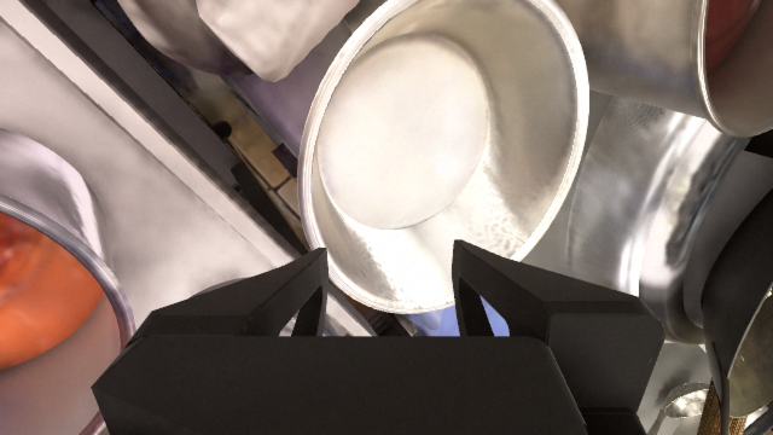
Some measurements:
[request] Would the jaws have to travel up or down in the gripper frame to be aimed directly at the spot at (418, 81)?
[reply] up
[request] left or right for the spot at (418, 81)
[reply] right
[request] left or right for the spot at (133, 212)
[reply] left
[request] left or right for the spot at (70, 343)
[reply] left
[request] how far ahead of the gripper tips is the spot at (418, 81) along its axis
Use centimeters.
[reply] 12.9
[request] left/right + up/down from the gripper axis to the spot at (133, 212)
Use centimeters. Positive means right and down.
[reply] (-16.5, 4.0)
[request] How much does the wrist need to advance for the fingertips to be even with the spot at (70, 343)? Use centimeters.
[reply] 5.8
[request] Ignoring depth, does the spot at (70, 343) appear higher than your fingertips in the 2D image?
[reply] no
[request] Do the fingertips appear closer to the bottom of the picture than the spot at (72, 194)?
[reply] yes
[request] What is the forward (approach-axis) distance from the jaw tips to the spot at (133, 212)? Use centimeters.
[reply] 12.1
